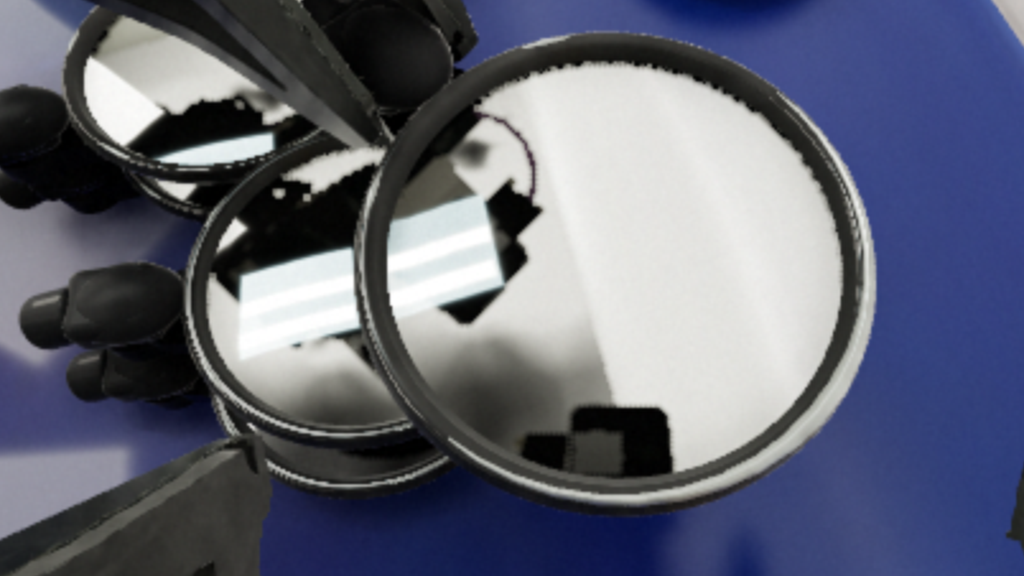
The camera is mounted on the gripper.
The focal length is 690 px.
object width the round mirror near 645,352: 78 mm
